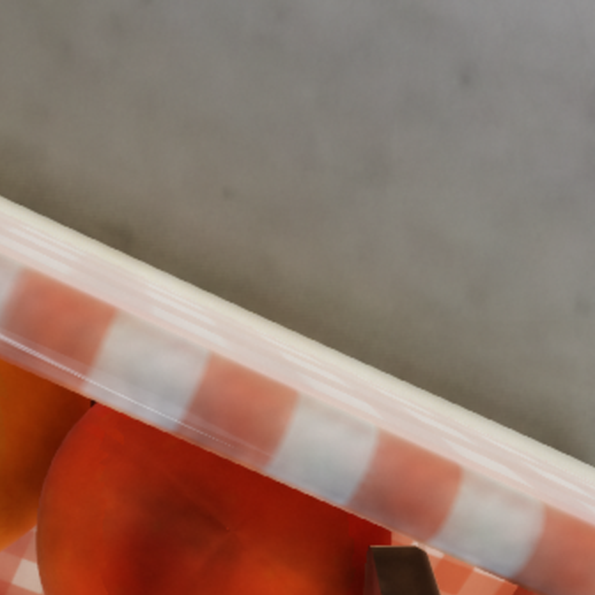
How much distance separates the camera from pixel <461, 110>?
14.5 cm
Please report the distance between the lens and pixel <271, 177>.
14.6 cm
Please tell me the depth of pixel <594, 222> as seen from the camera.
15.0 cm
What depth does the camera see pixel <73, 183> at?
14.5 cm
Say the depth of pixel <455, 30>.
14.2 cm
the camera and pixel <231, 151> less than 8 cm apart? (yes/no)
no
What is the depth value of pixel <372, 247>?
14.9 cm
